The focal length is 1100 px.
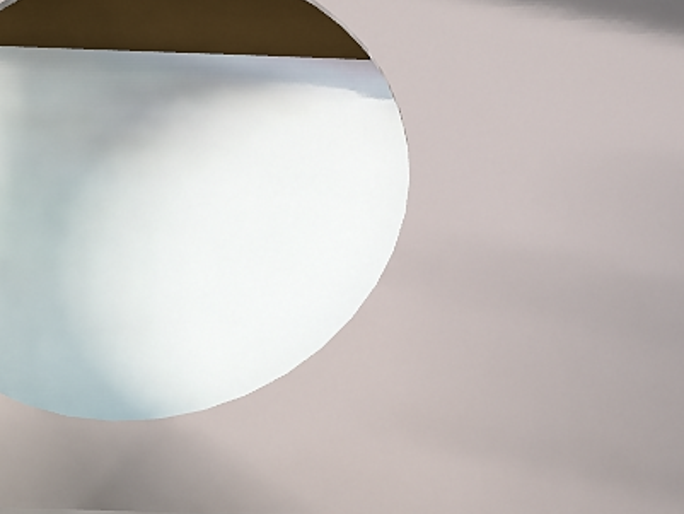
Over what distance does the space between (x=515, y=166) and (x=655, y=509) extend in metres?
0.042

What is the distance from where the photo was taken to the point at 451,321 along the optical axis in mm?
122

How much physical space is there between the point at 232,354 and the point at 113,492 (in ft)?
0.162

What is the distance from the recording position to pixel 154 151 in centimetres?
17.5

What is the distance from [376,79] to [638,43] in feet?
0.177

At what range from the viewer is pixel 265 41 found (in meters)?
0.172

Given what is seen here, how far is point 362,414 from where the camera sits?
11.8cm

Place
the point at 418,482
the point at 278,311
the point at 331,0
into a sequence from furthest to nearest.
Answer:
the point at 278,311, the point at 331,0, the point at 418,482

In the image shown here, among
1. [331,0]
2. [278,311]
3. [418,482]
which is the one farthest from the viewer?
[278,311]

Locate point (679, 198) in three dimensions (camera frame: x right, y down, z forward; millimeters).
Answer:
(39, -7, 127)

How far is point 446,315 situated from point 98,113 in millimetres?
80

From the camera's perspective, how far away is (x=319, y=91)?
17.8cm

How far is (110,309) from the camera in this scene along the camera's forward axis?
0.166 m

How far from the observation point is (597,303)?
0.403 feet

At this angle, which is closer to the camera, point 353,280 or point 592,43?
point 592,43

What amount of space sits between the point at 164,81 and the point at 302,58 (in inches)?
0.89

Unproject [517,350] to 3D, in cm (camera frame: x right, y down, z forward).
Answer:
(1.9, 1.0, 12.1)

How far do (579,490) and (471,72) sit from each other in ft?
0.169

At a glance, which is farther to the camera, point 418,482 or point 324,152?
point 324,152

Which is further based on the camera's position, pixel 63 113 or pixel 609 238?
pixel 63 113

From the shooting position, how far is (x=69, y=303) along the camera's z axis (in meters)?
0.166

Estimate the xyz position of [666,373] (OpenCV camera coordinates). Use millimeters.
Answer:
(36, 13, 120)

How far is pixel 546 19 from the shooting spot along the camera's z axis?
136 millimetres
